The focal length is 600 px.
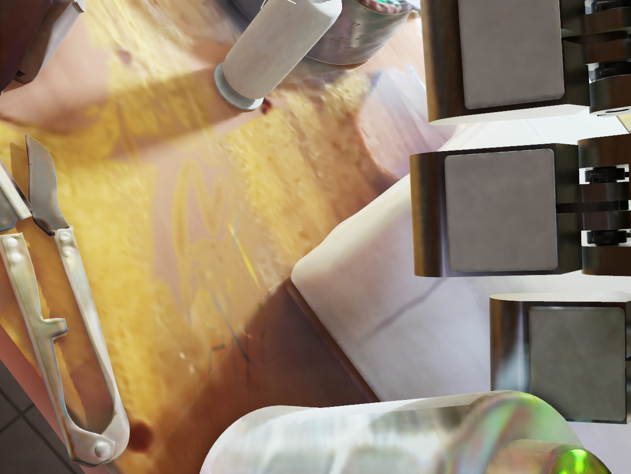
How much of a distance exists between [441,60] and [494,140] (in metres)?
0.088

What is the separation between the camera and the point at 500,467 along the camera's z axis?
0.111m

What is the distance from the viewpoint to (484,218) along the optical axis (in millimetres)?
133

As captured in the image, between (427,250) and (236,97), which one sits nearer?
(427,250)

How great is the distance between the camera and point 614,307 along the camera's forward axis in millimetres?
140

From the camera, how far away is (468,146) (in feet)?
0.676

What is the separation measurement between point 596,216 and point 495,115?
0.105ft

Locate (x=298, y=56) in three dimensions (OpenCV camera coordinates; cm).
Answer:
(-0.7, -7.2, 24.0)

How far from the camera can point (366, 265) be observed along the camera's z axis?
211mm

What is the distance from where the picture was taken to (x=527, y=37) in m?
0.124

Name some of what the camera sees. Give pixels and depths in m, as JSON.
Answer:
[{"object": "small thread spool", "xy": [277, 41], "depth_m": 0.232}, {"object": "silver thread snips", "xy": [76, 441], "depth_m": 0.170}]

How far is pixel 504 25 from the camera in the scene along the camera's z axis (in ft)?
0.412

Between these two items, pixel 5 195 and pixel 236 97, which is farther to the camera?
pixel 236 97

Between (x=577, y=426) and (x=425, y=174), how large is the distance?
112 mm

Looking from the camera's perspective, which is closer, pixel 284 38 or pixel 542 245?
pixel 542 245

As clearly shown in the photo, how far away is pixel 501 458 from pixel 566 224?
53 mm

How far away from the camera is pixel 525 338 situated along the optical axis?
0.477ft

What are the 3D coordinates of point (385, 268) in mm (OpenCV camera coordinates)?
(24, 11, 207)
